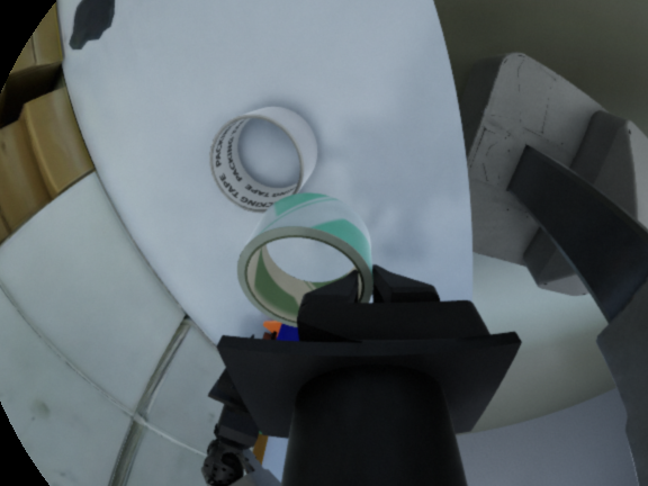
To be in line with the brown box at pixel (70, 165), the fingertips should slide 0.391 meters to the left.
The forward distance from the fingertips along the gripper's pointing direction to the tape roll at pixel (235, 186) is 0.066 meters.
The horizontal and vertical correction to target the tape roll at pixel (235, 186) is 0.115 meters to the left and 0.051 meters up.
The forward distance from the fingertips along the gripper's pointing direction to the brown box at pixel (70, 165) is 0.068 meters.
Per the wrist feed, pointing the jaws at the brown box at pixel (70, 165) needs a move up.
